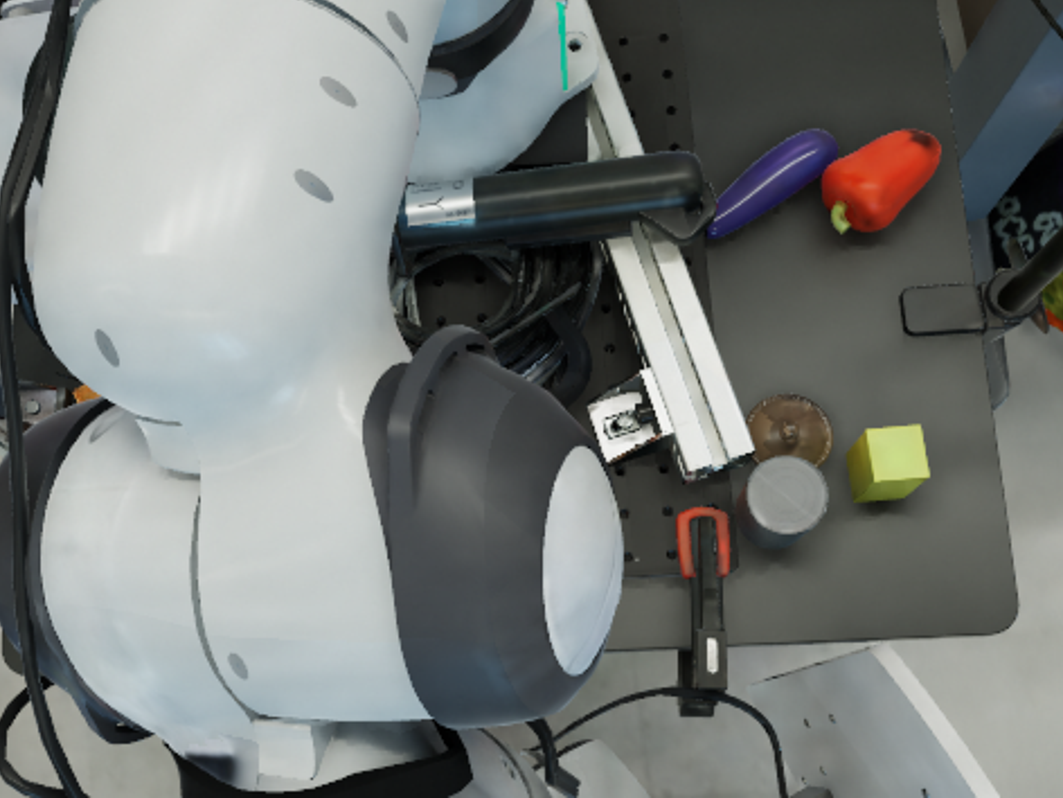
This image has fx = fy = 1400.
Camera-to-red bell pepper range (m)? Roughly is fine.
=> About 0.82 metres.
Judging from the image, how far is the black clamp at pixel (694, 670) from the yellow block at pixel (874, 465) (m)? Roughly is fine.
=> Roughly 0.15 metres in a straight line.
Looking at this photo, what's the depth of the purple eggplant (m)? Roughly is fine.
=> Close to 0.85 metres.
